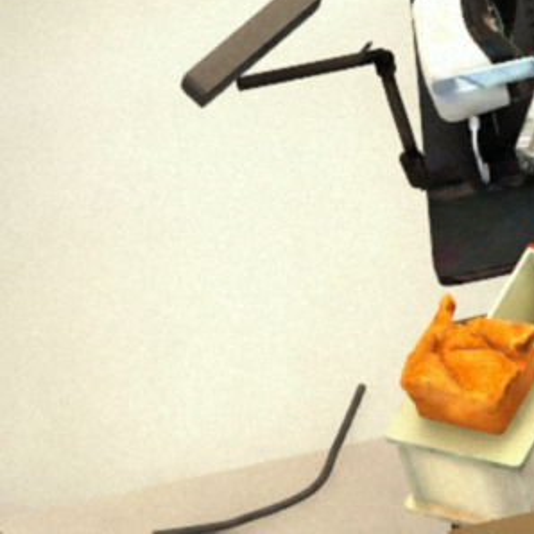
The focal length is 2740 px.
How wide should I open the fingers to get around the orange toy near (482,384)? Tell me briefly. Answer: About 0.12 meters, judging by the image.
